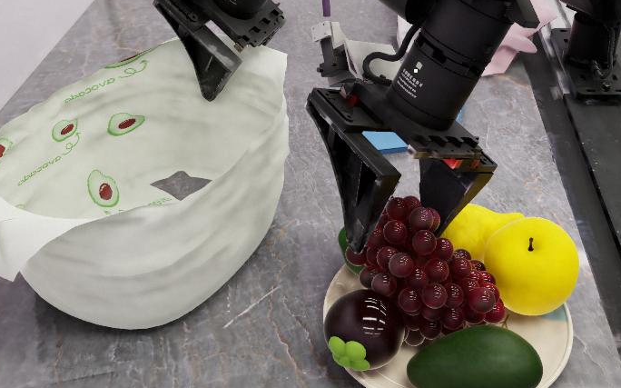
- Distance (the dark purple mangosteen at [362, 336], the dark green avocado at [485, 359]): 9.0 centimeters
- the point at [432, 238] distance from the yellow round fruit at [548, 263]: 10.3 centimeters
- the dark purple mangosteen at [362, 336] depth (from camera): 53.4 centimeters
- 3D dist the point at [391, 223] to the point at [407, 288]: 5.2 centimeters
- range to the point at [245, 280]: 67.5 centimeters
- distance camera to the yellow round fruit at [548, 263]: 56.7 centimeters
